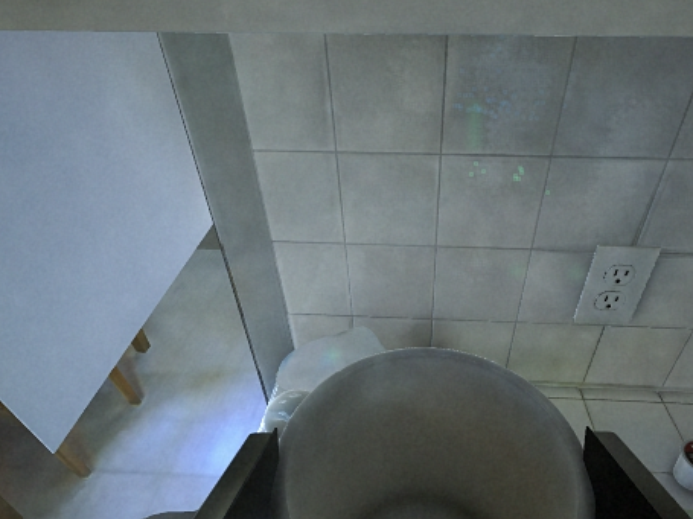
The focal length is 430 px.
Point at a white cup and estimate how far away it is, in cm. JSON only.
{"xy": [460, 484], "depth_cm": 18.9}
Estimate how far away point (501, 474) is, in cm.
16.4
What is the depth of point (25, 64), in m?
0.301
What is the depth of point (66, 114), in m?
0.338
